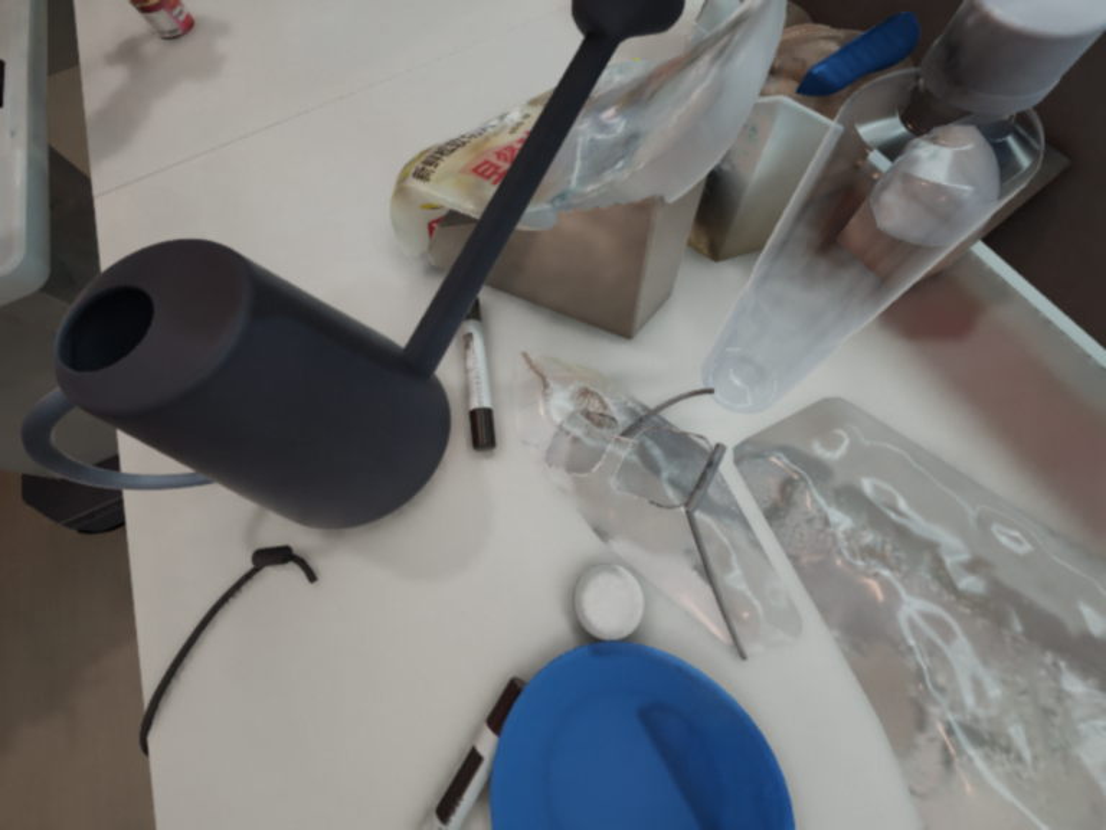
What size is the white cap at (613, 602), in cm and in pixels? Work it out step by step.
True span ~ 4.3 cm
Edges: (573, 602), (643, 602)
Span in the image = 643 - 573 = 70 px
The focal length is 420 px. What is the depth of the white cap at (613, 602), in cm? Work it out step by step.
Distance from the camera = focal length * true span / span in the image = 420 * 4.3 / 70 = 25.8 cm
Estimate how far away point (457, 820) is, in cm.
23.0
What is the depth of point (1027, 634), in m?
0.237
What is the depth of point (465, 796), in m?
0.232
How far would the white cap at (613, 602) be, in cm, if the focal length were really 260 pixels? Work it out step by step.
Distance from the camera = focal length * true span / span in the image = 260 * 4.3 / 70 = 16.0 cm
